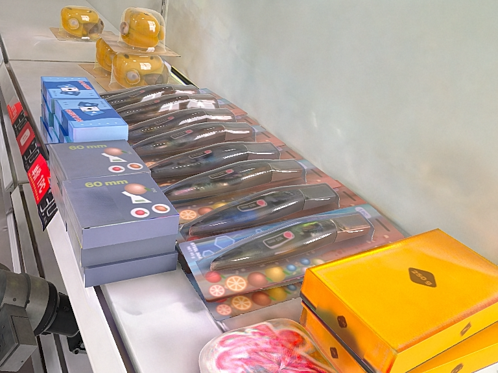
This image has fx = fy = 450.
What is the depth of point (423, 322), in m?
0.30
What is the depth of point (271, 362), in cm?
30.7
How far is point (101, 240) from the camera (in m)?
0.36
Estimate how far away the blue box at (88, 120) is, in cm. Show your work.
Actual span ≈ 7.5 cm
Endpoints: (59, 121), (123, 119)
Apparent span = √((123 − 59)² + (121 − 119)²) = 64 px
Distance = focal length × actual span ÷ apparent span = 450 × 7.5 ÷ 64 = 52.7 cm
